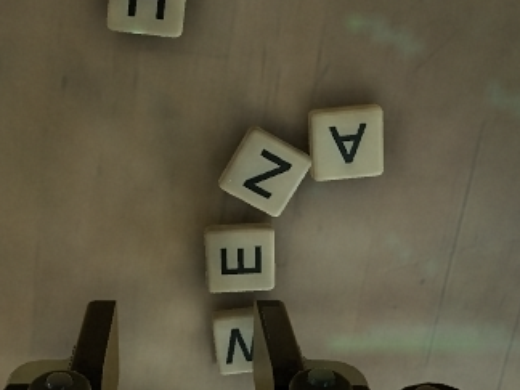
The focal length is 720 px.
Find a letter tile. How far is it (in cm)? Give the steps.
Position in the image: (352, 142)
Edges: (310, 144), (383, 140)
Apparent size = √((383 - 310)² + (144 - 140)²) = 73 px
Real size ≈ 1.9 cm
Depth = focal length · real size / apparent size = 720 · 1.9 / 73 = 18.7 cm
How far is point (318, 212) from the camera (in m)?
0.200
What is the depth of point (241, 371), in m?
0.209
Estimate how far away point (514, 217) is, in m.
0.201
